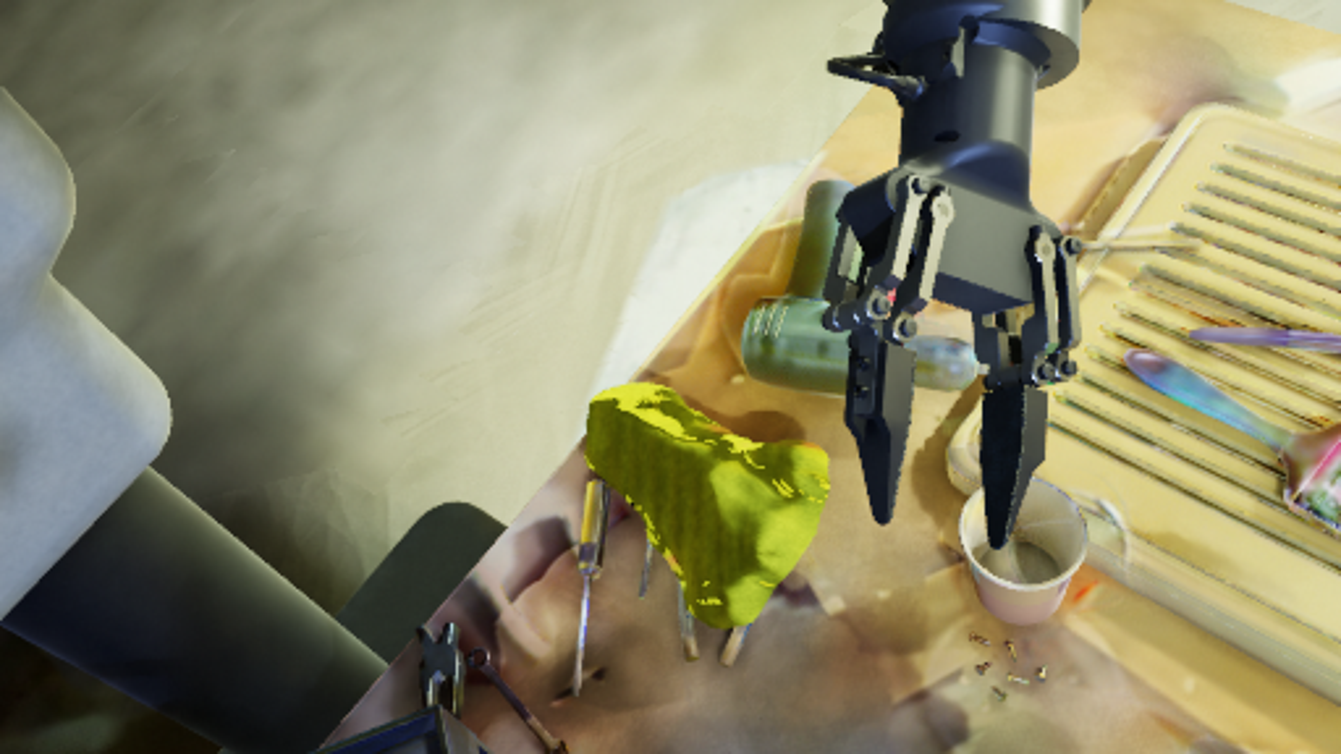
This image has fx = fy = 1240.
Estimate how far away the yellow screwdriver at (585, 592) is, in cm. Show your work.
Physical size: about 15.5 cm
Endpoints: (573, 695), (600, 479)
Apparent size = sqrt((600 - 573)^2 + (695 - 479)^2) = 218 px
Distance = focal length * physical size / apparent size = 1240 * 15.5 / 218 = 88.2 cm
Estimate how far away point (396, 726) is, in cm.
45.4
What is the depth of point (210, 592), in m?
0.835
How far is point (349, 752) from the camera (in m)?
0.460
